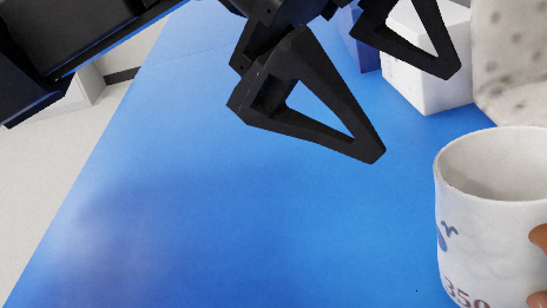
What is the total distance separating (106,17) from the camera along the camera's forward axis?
35.3 cm

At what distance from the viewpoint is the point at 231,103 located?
0.280 m

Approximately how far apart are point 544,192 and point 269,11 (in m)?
0.206

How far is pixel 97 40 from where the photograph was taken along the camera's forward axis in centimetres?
36.3

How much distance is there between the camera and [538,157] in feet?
1.002

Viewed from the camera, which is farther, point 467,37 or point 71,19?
point 467,37

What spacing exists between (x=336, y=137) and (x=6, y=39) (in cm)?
27.3

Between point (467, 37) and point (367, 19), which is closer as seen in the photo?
point (367, 19)

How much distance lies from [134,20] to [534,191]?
29.4 centimetres

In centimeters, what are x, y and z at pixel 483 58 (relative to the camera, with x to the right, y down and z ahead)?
(20.5, -9.3, 49.7)

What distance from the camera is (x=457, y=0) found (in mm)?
589

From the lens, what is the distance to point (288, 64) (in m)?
0.239

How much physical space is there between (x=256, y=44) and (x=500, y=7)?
11.51 inches

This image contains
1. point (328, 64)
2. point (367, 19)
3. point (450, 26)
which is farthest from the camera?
point (450, 26)

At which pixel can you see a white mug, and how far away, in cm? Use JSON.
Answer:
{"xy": [491, 214], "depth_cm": 25.3}

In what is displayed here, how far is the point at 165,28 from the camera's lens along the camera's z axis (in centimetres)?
126.1

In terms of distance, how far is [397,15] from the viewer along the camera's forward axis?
0.562 metres

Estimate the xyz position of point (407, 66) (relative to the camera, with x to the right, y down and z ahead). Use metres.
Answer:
(0.145, -0.094, 0.547)
